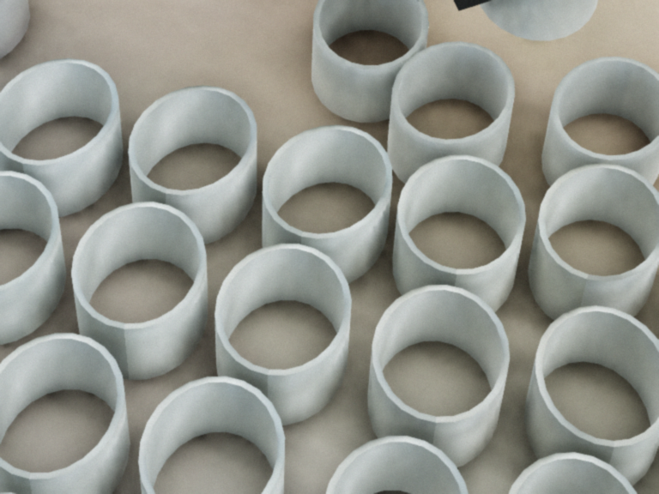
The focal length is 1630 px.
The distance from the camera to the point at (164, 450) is 12.8 inches.
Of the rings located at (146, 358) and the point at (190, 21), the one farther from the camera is the point at (190, 21).
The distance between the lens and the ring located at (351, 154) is 14.6 inches.
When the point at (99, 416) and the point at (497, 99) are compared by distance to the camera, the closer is the point at (99, 416).
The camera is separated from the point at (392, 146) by 14.9 inches.
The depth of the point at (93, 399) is 13.3 inches.
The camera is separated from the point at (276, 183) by 14.4 inches.
